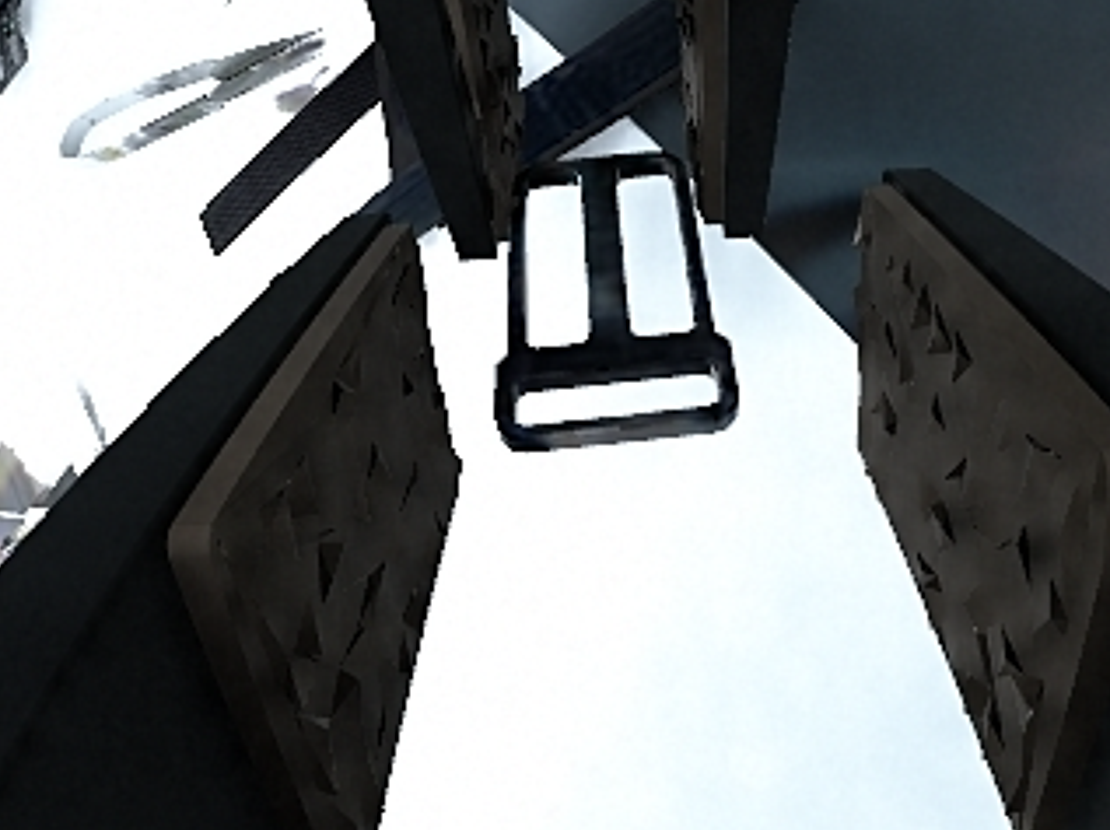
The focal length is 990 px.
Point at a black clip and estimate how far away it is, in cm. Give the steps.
Position in the image: (586, 358)
Opposite edges: (508, 310), (706, 289)
Apparent size = √((706 − 508)² + (310 − 289)²) = 199 px
Physical size ≈ 1.9 cm
Distance = focal length × physical size / apparent size = 990 × 1.9 / 199 = 9.5 cm
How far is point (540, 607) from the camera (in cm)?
19.1
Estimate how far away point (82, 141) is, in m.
0.265
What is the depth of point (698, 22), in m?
0.081
